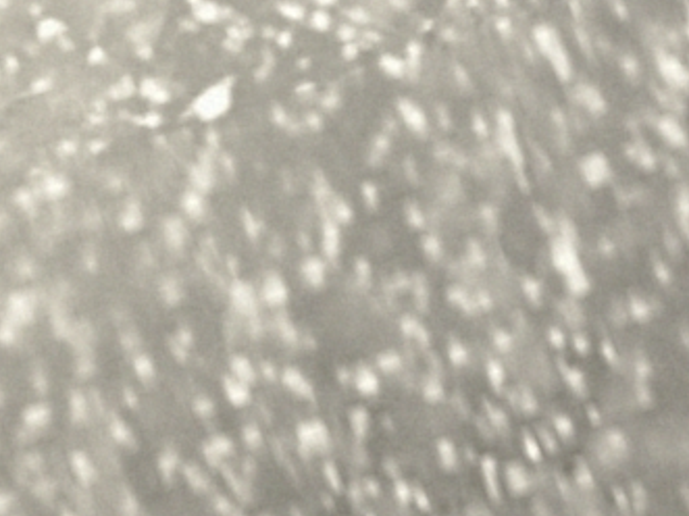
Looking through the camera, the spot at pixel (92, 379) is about 641 millimeters away.
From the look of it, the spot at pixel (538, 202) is 651 millimeters from the camera.
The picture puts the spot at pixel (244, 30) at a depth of 655 millimeters.
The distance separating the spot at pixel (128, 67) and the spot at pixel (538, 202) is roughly 45 millimeters.
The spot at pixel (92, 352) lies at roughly 642 millimeters from the camera.
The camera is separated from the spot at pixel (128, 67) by 653 millimeters.
